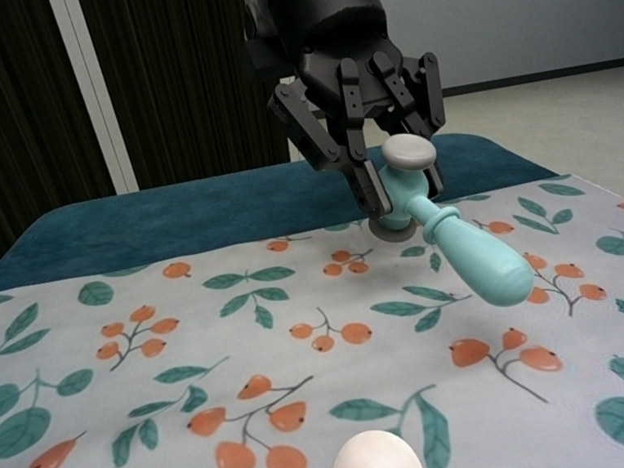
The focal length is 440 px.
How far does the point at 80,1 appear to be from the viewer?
2.920 feet

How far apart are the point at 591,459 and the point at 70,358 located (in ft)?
1.098

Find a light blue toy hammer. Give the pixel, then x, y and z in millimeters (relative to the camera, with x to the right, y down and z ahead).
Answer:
(492, 270), at (98, 20, 238)

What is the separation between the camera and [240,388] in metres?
0.282

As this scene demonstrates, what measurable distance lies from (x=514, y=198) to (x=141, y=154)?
34.47 inches

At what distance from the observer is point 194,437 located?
9.98 inches

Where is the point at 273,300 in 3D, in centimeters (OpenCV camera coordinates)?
(-3.2, 5.5, 35.9)

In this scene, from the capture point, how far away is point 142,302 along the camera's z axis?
1.233 ft

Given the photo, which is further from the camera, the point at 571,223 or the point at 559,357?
the point at 571,223

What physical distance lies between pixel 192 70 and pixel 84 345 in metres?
0.873

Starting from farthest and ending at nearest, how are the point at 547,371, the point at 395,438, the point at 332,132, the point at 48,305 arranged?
the point at 48,305 → the point at 332,132 → the point at 547,371 → the point at 395,438

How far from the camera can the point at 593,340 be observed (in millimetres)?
287

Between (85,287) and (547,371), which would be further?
(85,287)

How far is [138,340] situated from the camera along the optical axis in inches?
13.10

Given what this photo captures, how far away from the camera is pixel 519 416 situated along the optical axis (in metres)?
0.243

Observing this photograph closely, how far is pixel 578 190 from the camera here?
47.3 cm

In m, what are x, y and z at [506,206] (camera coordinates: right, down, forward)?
(0.204, -0.029, 0.459)

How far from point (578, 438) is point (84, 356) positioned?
322 millimetres
